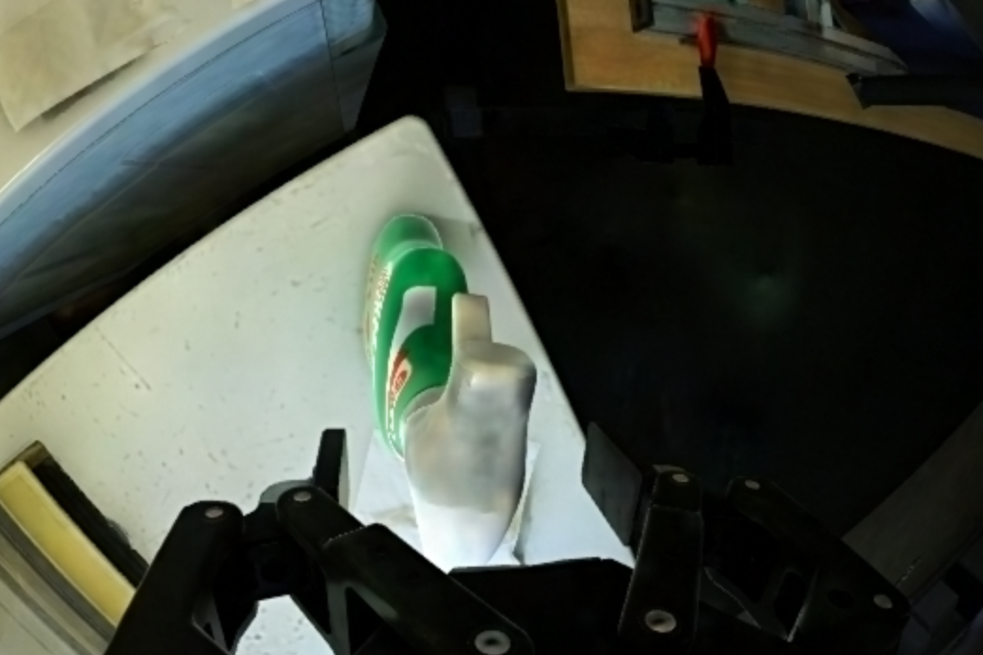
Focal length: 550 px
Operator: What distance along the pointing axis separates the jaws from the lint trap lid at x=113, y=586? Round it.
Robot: roughly 21 centimeters
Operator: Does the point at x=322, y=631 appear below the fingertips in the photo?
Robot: yes
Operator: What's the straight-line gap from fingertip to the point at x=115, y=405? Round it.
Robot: roughly 34 centimeters
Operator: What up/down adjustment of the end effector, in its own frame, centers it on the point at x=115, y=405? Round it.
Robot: down: 7 centimeters
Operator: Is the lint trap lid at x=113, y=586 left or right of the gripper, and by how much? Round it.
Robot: left: 28 centimeters
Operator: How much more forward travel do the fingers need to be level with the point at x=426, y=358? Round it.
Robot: roughly 7 centimeters
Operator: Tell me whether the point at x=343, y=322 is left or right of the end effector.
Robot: left
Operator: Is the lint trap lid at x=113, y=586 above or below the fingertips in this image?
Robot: below
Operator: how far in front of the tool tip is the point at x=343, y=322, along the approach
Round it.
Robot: roughly 24 centimeters
